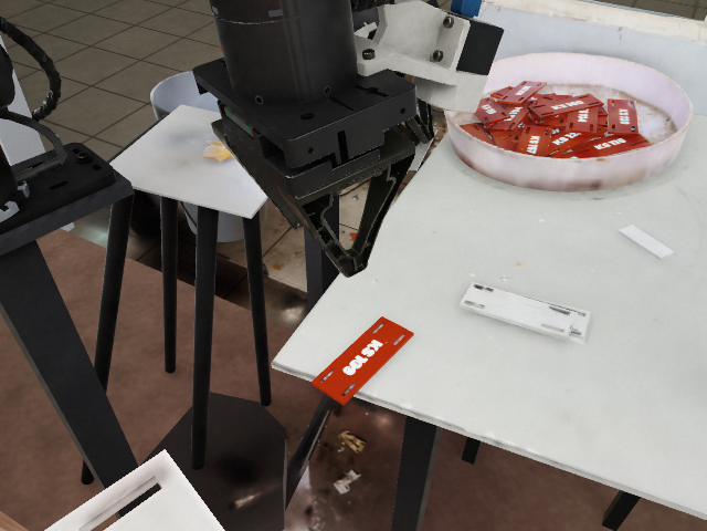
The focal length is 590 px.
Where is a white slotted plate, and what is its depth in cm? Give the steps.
Position in the image: (539, 318)
Edges: (465, 295), (571, 326)
Size in pixels = sqrt((571 - 465)^2 + (326 - 295)^2) = 110 px
Actual size: about 7.5 cm
Distance from the camera = focal length * actual size / size in pixels = 590 * 7.5 / 110 = 40.2 cm
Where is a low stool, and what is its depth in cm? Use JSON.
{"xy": [199, 392], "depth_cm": 77.7}
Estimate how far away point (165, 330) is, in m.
1.07
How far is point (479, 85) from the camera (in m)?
0.31
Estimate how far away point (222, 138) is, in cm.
29.9
